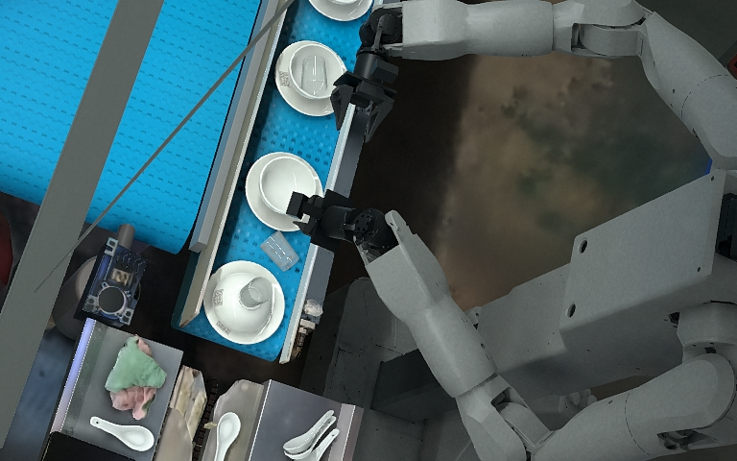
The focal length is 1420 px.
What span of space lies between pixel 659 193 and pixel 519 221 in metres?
0.494

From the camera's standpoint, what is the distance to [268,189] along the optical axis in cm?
270.7

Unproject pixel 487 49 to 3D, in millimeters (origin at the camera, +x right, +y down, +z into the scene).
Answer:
(220, -333, 2607)

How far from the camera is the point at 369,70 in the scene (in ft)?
8.448

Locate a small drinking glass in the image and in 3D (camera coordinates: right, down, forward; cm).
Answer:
[262, 286], at (-19.2, 10.2, 256.9)

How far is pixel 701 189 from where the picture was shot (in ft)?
7.108

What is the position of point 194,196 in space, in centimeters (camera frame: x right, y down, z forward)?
(-32.8, -6.4, 266.6)

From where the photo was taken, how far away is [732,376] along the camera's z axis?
2.119m

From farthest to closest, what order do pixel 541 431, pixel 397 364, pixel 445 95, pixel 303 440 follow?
pixel 445 95 → pixel 397 364 → pixel 303 440 → pixel 541 431

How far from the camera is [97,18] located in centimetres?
267.9

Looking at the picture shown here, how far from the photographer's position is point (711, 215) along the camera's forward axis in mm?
2116

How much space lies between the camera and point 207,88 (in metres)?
2.733

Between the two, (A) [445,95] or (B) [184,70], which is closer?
(B) [184,70]

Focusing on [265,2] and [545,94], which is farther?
[545,94]

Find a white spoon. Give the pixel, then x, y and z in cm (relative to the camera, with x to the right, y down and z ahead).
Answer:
(145, 442), at (-39.6, 37.5, 251.2)

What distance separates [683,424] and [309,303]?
804 millimetres

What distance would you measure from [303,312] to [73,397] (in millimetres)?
462

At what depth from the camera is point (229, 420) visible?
8.547 feet

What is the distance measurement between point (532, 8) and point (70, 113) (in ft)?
2.852
